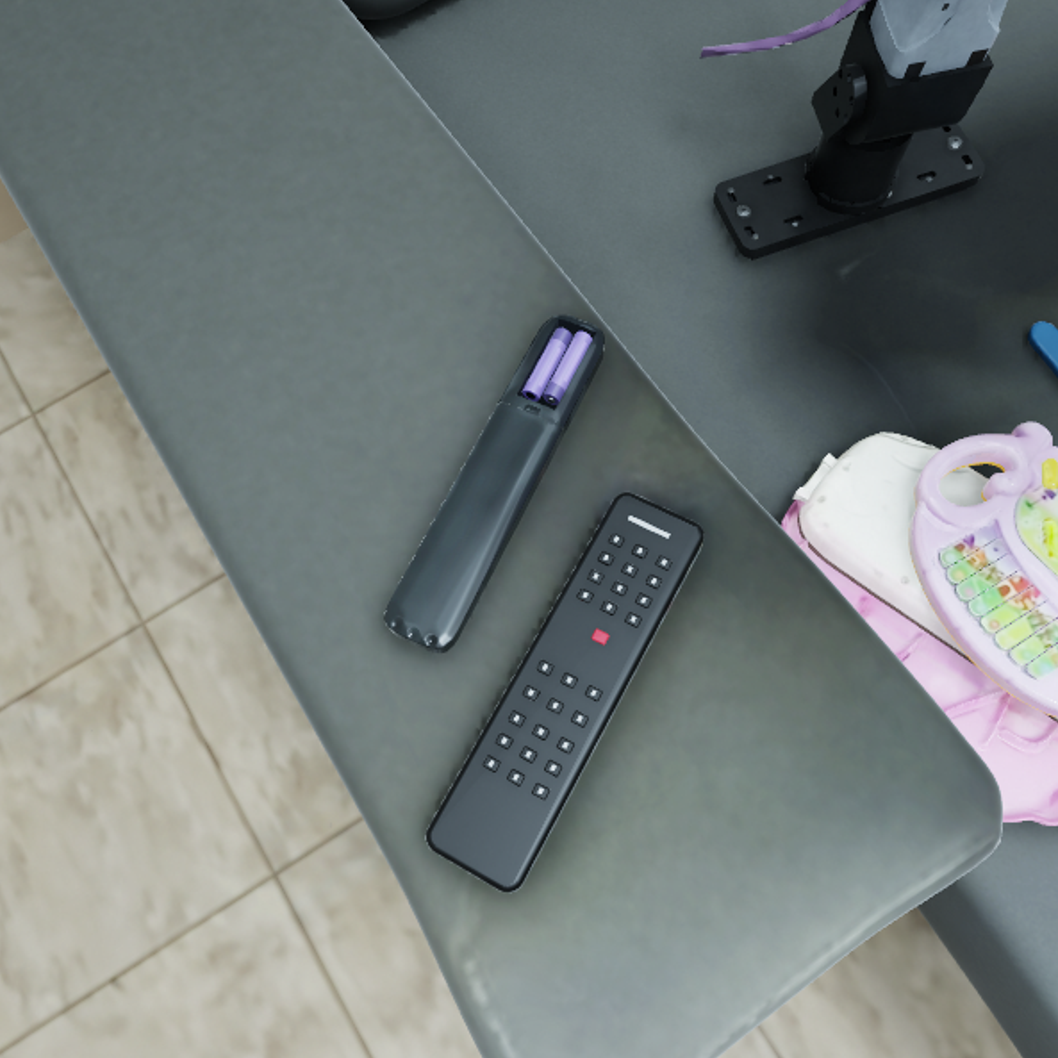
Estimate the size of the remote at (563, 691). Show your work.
Actual span ≈ 19.9 cm
Opposite edges: (467, 871), (662, 506)
Apparent span = √((662 - 467)² + (871 - 506)²) = 414 px
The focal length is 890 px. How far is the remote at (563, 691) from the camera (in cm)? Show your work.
Depth = focal length · actual span / apparent span = 890 · 19.9 / 414 = 42.8 cm
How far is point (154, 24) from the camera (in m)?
0.610
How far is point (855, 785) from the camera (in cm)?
41.7
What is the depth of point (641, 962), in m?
0.401
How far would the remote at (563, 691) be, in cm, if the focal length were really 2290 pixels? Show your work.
Depth = focal length · actual span / apparent span = 2290 · 19.9 / 414 = 110.1 cm
